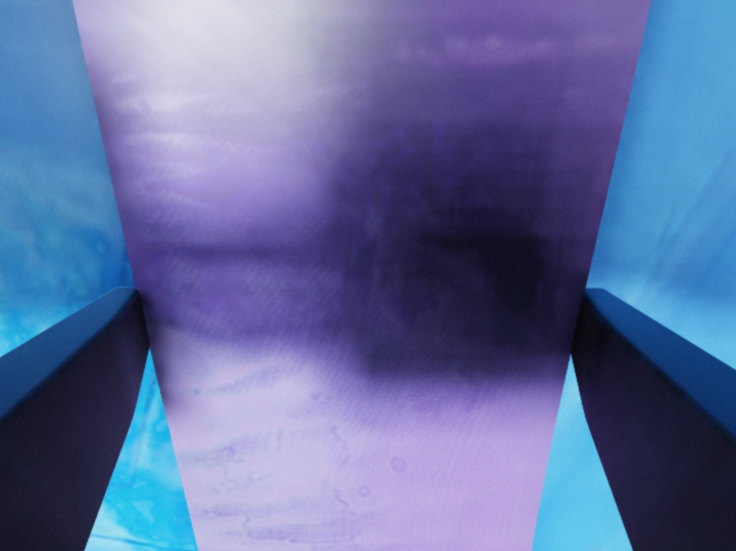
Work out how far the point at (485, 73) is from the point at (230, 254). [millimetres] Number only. 46
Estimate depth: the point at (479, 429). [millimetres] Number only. 127
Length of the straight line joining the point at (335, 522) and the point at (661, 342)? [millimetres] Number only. 76
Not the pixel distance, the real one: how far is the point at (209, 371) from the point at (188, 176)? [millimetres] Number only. 37
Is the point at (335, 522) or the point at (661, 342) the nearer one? point at (661, 342)
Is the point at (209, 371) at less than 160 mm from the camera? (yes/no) yes
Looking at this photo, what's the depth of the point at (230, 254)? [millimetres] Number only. 108
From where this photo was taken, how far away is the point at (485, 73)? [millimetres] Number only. 91
